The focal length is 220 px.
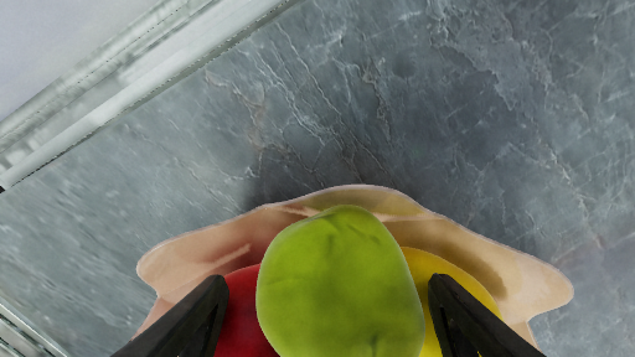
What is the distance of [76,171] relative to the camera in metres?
0.159

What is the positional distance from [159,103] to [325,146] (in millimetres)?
111

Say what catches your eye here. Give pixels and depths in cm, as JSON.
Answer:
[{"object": "yellow-green pear", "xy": [345, 268], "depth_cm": 6.8}]

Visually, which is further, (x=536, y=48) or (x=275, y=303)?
(x=536, y=48)

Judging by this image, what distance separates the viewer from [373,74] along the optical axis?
0.435ft

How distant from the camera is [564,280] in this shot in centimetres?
9.2

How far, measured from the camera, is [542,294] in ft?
0.339

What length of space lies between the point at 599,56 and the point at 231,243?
236 millimetres

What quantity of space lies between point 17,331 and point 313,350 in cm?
35.3

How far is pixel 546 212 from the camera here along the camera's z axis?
15.8 centimetres

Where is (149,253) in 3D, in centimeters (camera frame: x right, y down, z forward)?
(-7.1, 3.2, 9.2)

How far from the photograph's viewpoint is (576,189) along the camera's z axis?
15.2cm

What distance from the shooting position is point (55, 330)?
0.213 metres

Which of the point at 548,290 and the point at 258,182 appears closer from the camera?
the point at 548,290

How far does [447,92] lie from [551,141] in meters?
0.079

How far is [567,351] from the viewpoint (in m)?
0.202

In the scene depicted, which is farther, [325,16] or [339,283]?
[325,16]

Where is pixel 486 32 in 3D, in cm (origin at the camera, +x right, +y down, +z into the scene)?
(9.6, -8.3, 12.4)
